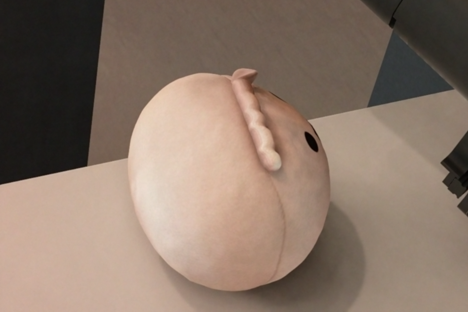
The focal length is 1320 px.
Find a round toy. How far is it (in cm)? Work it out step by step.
Position in the image: (243, 218)
Edges: (148, 103), (304, 259)
Size in pixels = √((304 - 148)² + (259 - 103)²) = 221 px
Physical size ≈ 8.9 cm
Depth = focal length × physical size / size in pixels = 1320 × 8.9 / 221 = 53.2 cm
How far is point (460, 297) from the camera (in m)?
0.580
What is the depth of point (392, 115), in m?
0.646
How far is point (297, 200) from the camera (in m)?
0.516
